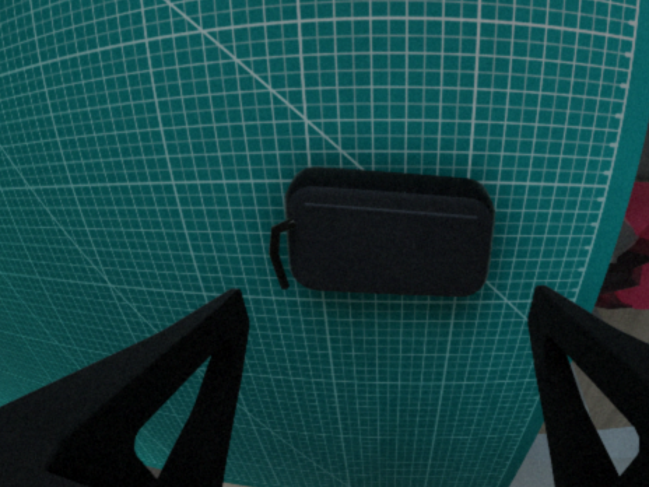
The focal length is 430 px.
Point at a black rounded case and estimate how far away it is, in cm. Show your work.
Location: (368, 237)
Edges: (273, 226), (493, 237)
Span in pixels = √((493 - 273)² + (237 - 226)²) = 220 px
True span ≈ 6.7 cm
Depth = focal length · true span / span in pixels = 430 · 6.7 / 220 = 13.1 cm
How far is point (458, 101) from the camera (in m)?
0.12
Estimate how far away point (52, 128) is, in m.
0.13
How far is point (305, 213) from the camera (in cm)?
12.6
